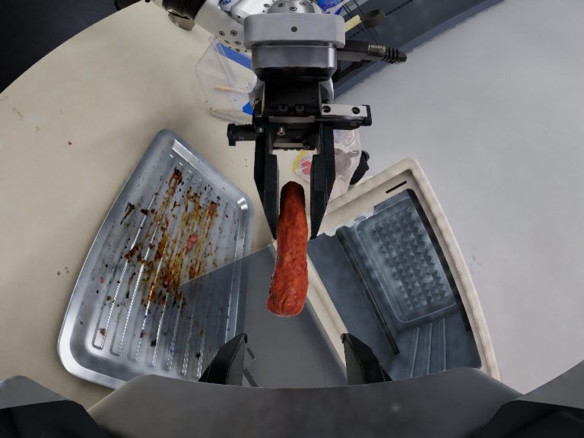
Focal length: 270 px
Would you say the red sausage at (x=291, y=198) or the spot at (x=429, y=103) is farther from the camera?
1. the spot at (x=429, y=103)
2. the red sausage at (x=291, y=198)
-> 1.
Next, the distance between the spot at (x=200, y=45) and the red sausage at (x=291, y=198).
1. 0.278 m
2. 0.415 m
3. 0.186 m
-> 2.
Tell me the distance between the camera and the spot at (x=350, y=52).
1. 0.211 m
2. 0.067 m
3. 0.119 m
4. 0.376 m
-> 3.
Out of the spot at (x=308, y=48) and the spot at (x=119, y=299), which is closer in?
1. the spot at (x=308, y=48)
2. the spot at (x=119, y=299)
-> 1.
